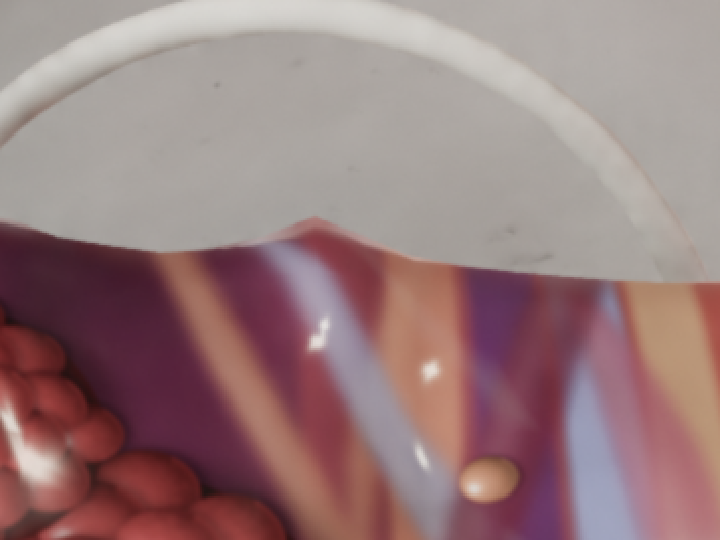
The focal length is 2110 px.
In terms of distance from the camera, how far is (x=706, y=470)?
88mm

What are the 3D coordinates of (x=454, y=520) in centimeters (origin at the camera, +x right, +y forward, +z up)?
(0.4, 8.7, -1.0)

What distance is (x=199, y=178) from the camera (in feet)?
1.88

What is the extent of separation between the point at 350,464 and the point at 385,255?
0.50 inches

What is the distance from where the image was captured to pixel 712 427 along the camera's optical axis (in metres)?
0.09

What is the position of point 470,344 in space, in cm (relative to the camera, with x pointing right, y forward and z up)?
(0.5, 9.2, -0.3)

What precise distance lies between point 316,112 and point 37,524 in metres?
0.51

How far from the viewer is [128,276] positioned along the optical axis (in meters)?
0.09

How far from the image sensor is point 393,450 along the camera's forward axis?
0.09 metres

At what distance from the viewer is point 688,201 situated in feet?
1.87

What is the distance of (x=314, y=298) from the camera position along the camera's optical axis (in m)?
0.09

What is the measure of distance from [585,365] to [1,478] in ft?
0.09

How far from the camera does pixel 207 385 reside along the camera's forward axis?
0.289 feet

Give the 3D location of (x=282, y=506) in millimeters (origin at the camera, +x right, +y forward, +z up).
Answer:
(-3, 84, -9)

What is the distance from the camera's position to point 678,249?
175mm
